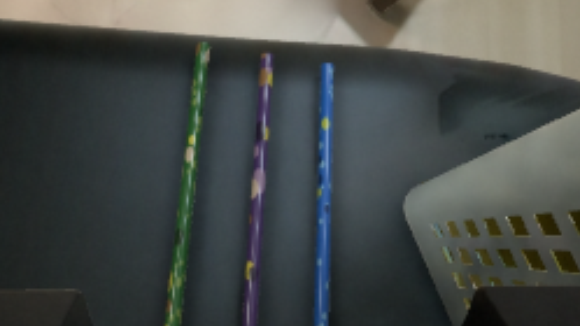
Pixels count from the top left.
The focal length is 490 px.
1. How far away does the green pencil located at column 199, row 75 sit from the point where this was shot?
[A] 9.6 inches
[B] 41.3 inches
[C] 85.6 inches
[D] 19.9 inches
[A]
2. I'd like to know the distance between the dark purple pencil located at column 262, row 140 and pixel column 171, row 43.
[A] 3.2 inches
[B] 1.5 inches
[A]
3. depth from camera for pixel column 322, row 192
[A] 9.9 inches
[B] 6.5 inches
[A]
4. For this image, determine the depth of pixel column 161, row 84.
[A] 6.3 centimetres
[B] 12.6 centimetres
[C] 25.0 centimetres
[C]
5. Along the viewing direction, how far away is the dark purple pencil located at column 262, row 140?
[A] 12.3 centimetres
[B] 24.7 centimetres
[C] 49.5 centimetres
[B]
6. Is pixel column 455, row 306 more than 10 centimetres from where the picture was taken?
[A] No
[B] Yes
[B]
